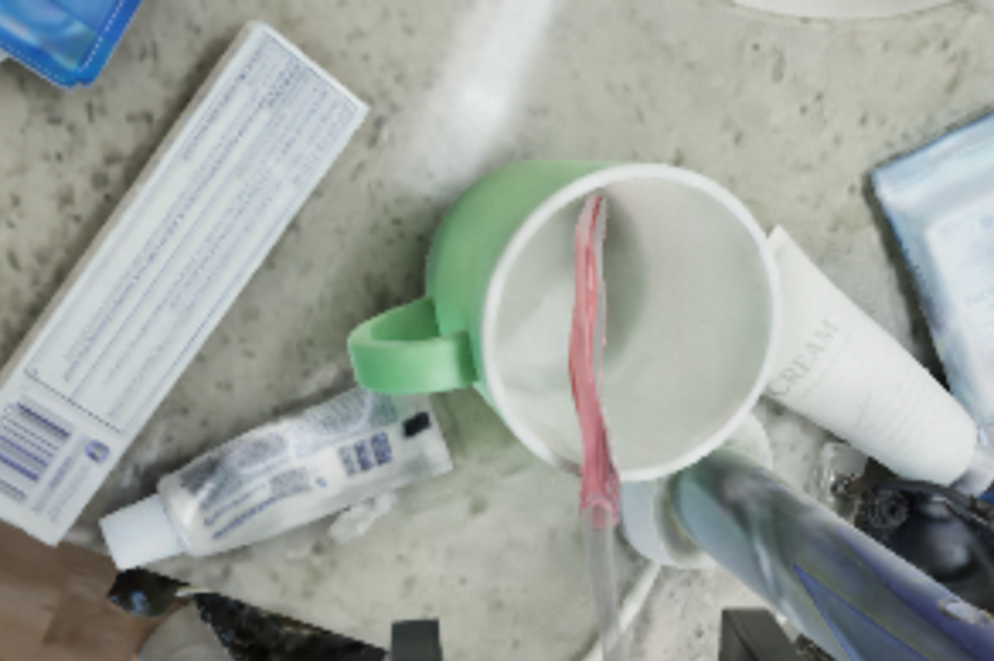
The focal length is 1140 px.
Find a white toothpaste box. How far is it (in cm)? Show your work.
Location: (79, 431)
Edges: (91, 245), (210, 330)
Size in the image = √((210 - 91)² + (330 - 245)²) = 146 px
Physical size ≈ 3.5 cm
Distance from the camera = focal length × physical size / size in the image = 1140 × 3.5 / 146 = 27.3 cm
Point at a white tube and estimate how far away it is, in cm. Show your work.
Location: (815, 373)
Edges: (805, 415), (884, 333)
Size in the image = √((884 - 805)² + (415 - 333)²) = 114 px
Physical size ≈ 3.5 cm
Distance from the camera = focal length × physical size / size in the image = 1140 × 3.5 / 114 = 35.0 cm
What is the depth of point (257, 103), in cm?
28.5
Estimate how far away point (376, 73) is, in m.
0.318
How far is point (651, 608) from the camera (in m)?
0.397
